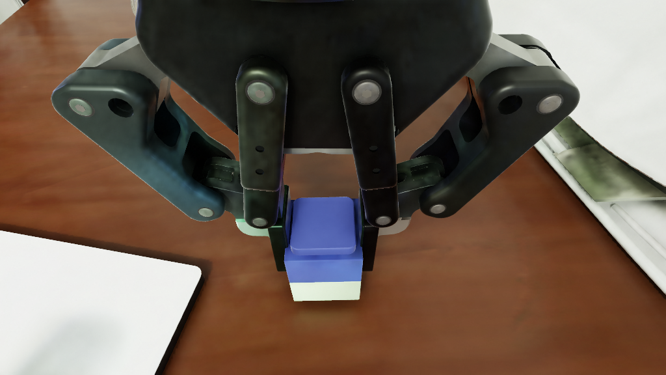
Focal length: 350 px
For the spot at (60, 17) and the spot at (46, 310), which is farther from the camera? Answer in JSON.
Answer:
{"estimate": "spot at (60, 17)"}
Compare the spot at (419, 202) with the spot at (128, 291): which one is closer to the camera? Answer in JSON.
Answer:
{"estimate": "spot at (419, 202)"}
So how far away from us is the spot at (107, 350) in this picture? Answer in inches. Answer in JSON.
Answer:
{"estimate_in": 6}
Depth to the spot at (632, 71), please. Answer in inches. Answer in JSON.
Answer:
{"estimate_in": 7}
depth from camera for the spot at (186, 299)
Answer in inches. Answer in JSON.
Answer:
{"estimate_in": 7}
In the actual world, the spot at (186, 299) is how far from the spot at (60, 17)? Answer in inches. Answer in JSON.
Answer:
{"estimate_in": 16}
